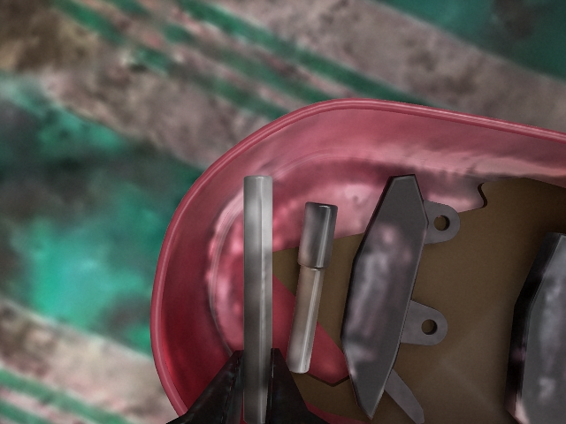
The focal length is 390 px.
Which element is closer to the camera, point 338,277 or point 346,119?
point 346,119

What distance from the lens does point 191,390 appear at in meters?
0.121

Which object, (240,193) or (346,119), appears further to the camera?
(240,193)

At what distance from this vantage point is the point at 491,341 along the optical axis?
0.146 m

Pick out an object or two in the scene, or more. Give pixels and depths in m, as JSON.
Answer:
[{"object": "stepped metal cylinder", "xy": [318, 212], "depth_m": 0.136}]

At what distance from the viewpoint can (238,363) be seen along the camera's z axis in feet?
0.275

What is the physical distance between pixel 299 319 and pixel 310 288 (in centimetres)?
1.2

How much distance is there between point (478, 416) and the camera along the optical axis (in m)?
0.146

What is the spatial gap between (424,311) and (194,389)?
0.278 ft

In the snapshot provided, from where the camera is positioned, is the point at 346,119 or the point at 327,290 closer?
the point at 346,119

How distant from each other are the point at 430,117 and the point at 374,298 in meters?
0.067

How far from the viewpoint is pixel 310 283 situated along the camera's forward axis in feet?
0.453

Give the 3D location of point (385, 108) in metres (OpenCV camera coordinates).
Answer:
(0.029, -0.030, 0.112)

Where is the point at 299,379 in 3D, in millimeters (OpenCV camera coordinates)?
(6, 63, 146)

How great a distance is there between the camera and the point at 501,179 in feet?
0.485

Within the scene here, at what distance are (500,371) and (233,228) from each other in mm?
114

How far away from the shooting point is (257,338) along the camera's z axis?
0.293 ft

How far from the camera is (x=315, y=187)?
149 millimetres
